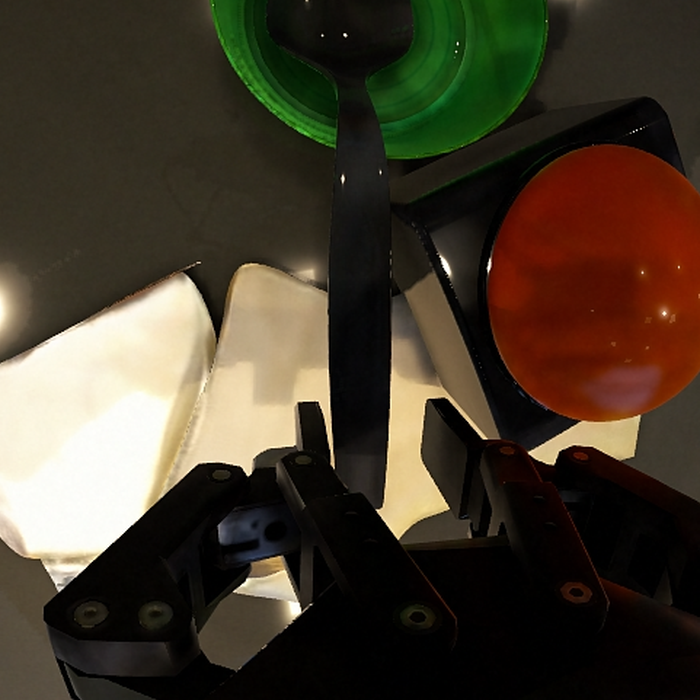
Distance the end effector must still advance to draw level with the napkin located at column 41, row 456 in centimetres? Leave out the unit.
7.2
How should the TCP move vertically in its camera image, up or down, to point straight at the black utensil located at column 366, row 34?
up
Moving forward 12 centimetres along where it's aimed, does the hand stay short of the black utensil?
No
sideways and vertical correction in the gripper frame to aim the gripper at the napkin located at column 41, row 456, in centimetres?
left: 14.3 / down: 4.8
